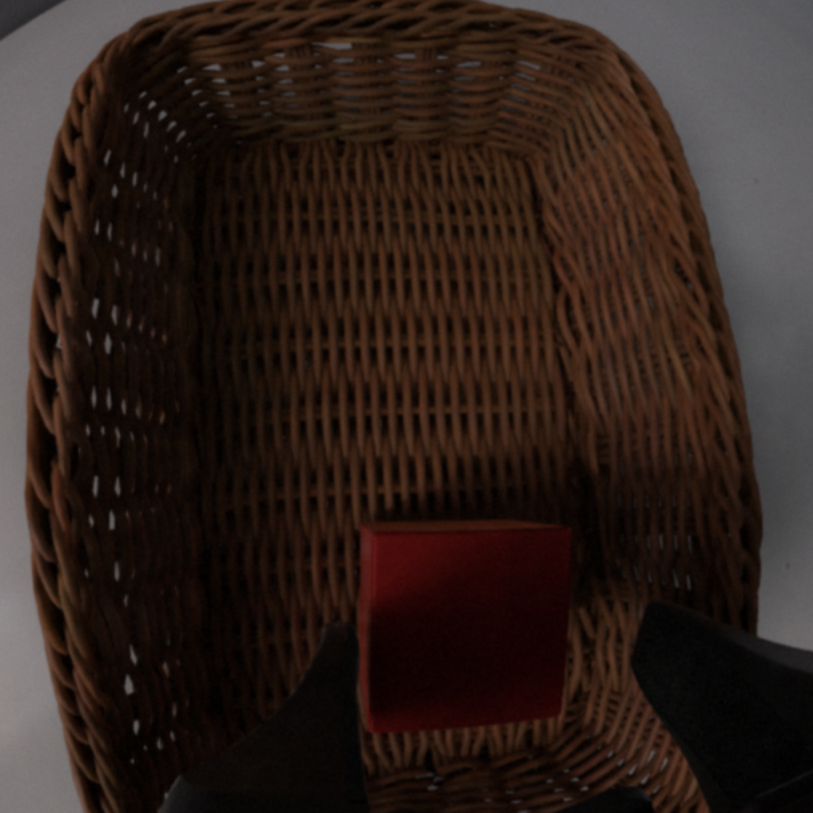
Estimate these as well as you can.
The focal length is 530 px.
Need the left-right offset of point (278, 14) wrt the fingertips. Measure in millimeters. Answer in a sentence.
Answer: My estimate is 61 mm to the left.
How far forward along the gripper's pointing direction does point (278, 14) sit relative to the gripper's fingertips (millimeters)? Tell me briefly.
Answer: About 54 mm.
How far is point (622, 174) in front of your fingers, counting only the gripper's forward direction (millimeters)? Tell me briefly.
Answer: Around 58 mm to go.
how far in front of the tool tip is point (243, 167), along the approach
Measure in millimeters. Tell me briefly.
Answer: About 90 mm.
side-to-side offset of point (243, 167) from fingertips
Measure in millimeters. Answer in a sentence.
Answer: That's 76 mm to the left.
Please state the horizontal and vertical adjustment that aligns the gripper's axis with point (622, 174). Measure in millimeters. Answer in a sentence.
Answer: That's 57 mm to the right and 133 mm up.
